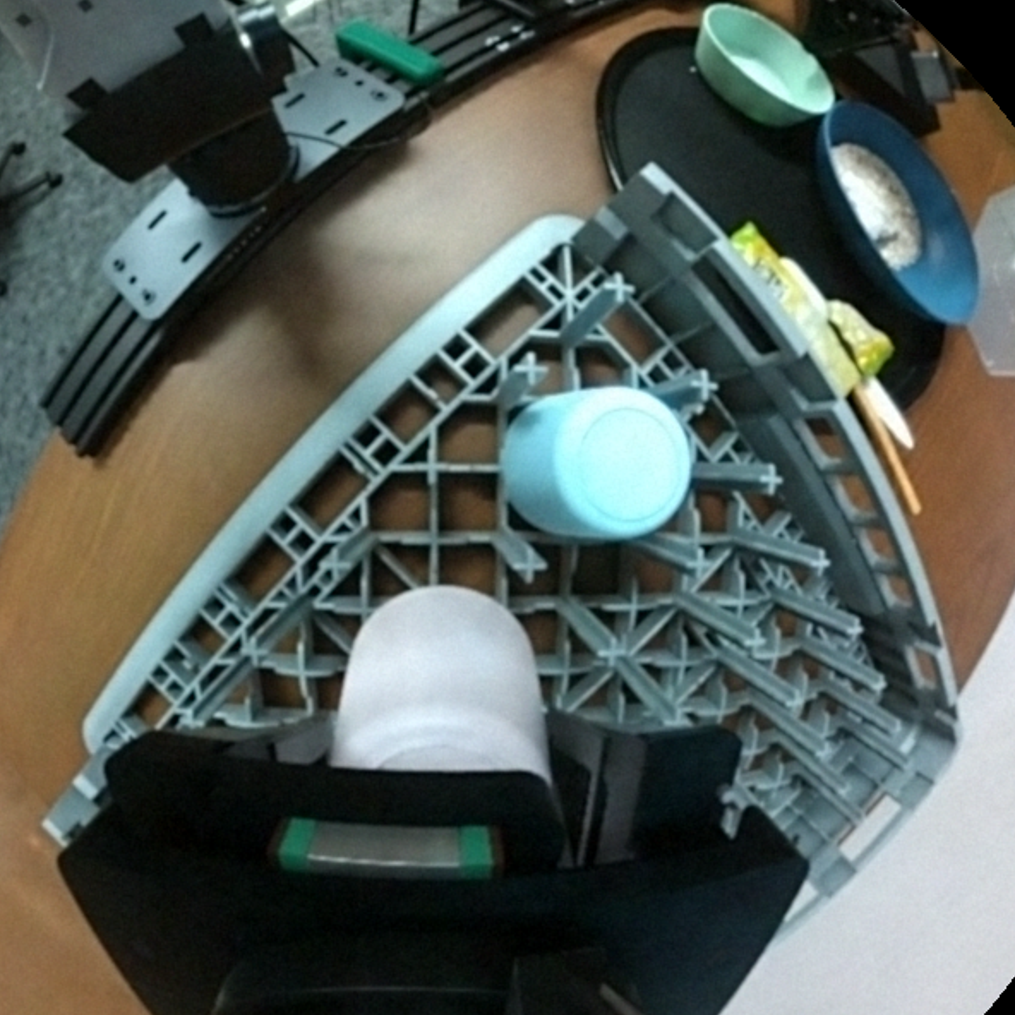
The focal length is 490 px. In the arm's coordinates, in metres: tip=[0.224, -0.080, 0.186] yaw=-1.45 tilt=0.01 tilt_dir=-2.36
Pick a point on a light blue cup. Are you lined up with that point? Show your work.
Light blue cup: at (559, 470)
Going straight down, the gripper lands at: (439, 615)
Error right in the image ≈ 0.043 m
Error up in the image ≈ 0.078 m
Image right, in the arm's axes = (cos(yaw), sin(yaw)) = (cos(-1.45), sin(-1.45)) = (0.121, -0.993)
Image up, in the arm's axes = (-sin(yaw), cos(yaw)) = (0.993, 0.121)
Move = error right * image right + error up * image up = 0.043 * (0.121, -0.993) + 0.078 * (0.993, 0.121) = (0.083, -0.033) m
New position = tip + move = (0.224, -0.080) + (0.083, -0.033) = (0.307, -0.113) m
Distance to move = sqrt(0.083^2 + (-0.033)^2) = 0.089 m
Lined up (within 0.02 m)? 0.089 >= 0.02, so no
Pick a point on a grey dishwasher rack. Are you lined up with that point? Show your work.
Grey dishwasher rack: at (657, 251)
Going straight down, the gripper lands at: (439, 615)
Error right in the image ≈ 0.107 m
Error up in the image ≈ 0.192 m
Image right, in the arm's axes = (cos(yaw), sin(yaw)) = (cos(-1.45), sin(-1.45)) = (0.121, -0.993)
Image up, in the arm's axes = (-sin(yaw), cos(yaw)) = (0.993, 0.121)
Move = error right * image right + error up * image up = 0.107 * (0.121, -0.993) + 0.192 * (0.993, 0.121) = (0.204, -0.083) m
New position = tip + move = (0.224, -0.080) + (0.204, -0.083) = (0.428, -0.163) m
Distance to move = sqrt(0.204^2 + (-0.083)^2) = 0.220 m
Lined up (within 0.02 m)? 0.220 >= 0.02, so no
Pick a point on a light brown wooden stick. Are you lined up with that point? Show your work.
Light brown wooden stick: at (871, 412)
Going straight down, the gripper lands at: (439, 615)
Error right in the image ≈ 0.299 m
Error up in the image ≈ 0.135 m
Image right, in the arm's axes = (cos(yaw), sin(yaw)) = (cos(-1.45), sin(-1.45)) = (0.121, -0.993)
Image up, in the arm's axes = (-sin(yaw), cos(yaw)) = (0.993, 0.121)
Move = error right * image right + error up * image up = 0.299 * (0.121, -0.993) + 0.135 * (0.993, 0.121) = (0.170, -0.281) m
New position = tip + move = (0.224, -0.080) + (0.170, -0.281) = (0.394, -0.361) m
Distance to move = sqrt(0.170^2 + (-0.281)^2) = 0.328 m
Lined up (within 0.02 m)? 0.328 >= 0.02, so no
